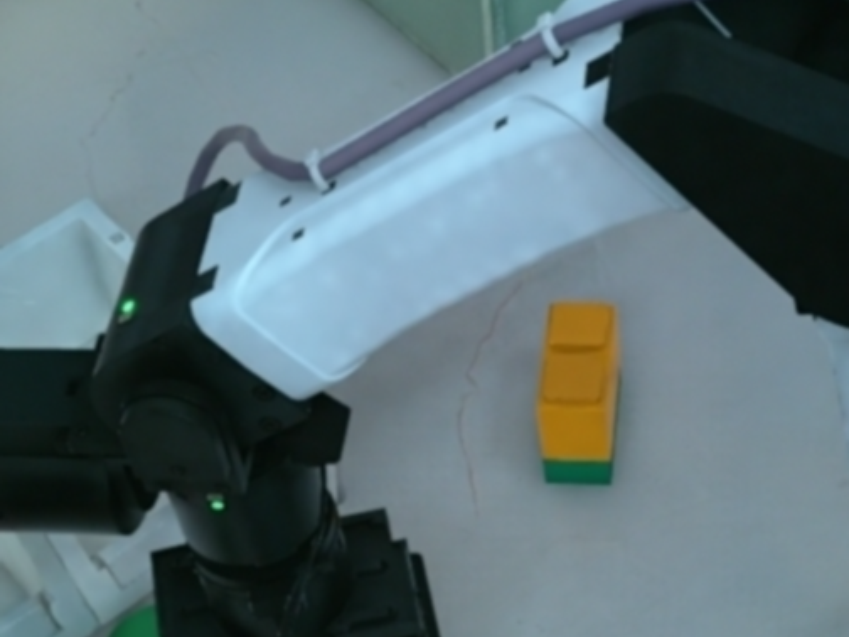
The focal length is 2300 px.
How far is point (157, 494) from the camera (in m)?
0.861
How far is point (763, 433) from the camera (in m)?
1.109
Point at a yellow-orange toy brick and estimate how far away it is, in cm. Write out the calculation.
Location: (578, 388)
Endpoints: (576, 353), (576, 460)
Size in pixels = 460 - 353 = 107 px
Real size: about 5.2 cm
Depth = focal length * real size / size in pixels = 2300 * 5.2 / 107 = 111.8 cm
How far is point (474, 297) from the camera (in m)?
1.180
